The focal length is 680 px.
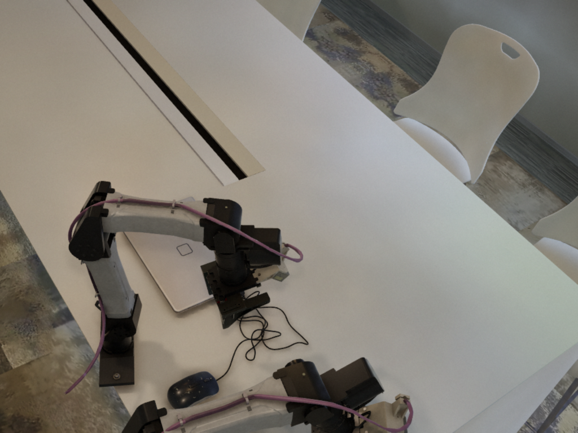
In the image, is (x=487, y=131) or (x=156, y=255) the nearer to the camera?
(x=156, y=255)

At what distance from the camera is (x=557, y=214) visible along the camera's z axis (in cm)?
241.4

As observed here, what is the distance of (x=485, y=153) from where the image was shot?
2592mm

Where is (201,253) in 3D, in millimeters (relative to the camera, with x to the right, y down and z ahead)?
(-224, 94, 1740)

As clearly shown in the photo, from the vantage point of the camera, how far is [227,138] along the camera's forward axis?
82.64 inches

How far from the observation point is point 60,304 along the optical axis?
2.839 metres

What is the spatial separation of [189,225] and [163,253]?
546mm

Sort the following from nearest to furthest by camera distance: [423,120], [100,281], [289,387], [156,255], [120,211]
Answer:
[289,387]
[120,211]
[100,281]
[156,255]
[423,120]

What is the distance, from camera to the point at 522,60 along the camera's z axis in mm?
2532

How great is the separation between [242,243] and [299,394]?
1.160 ft

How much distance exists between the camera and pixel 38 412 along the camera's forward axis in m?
2.507

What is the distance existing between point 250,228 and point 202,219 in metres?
0.109

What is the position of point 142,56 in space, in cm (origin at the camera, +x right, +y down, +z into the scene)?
(-50.1, -54.8, 233.2)

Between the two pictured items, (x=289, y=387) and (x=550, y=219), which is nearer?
(x=289, y=387)

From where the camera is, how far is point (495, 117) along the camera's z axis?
2604mm

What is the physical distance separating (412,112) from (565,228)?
2.563 feet

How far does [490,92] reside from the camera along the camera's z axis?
2.642 m
